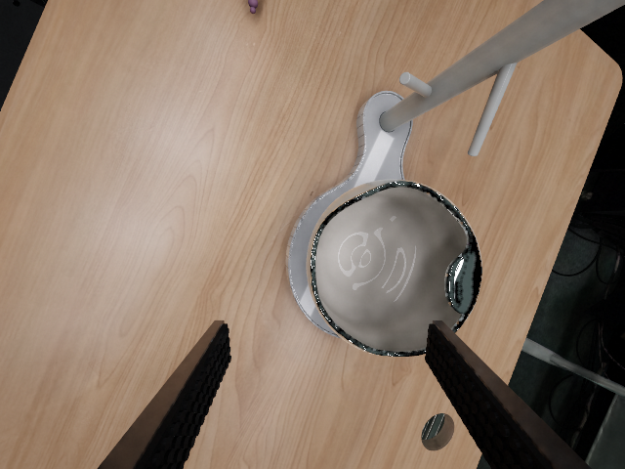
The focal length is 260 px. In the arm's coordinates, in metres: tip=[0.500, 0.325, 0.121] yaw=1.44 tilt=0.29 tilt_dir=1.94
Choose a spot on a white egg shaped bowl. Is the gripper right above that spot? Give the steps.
White egg shaped bowl: at (382, 232)
Going straight down, the gripper lands at: (290, 274)
Offset right in the image: about 0.092 m
Offset up in the image: about 0.039 m
Image right, in the arm's axes = (cos(yaw), sin(yaw)) = (cos(1.44), sin(1.44)) = (0.130, 0.991)
Image up, in the arm's axes = (-sin(yaw), cos(yaw)) = (-0.991, 0.130)
Move = offset right * image right + offset up * image up = 0.092 * (0.130, 0.991) + 0.039 * (-0.991, 0.130) = (-0.027, 0.096) m
New position = tip + move = (0.500, 0.325) + (-0.027, 0.096) = (0.473, 0.421) m
Length of the move = sqrt((-0.027)^2 + 0.096^2) = 0.100 m
Lined up (within 0.02 m)? 0.100 >= 0.02, so no
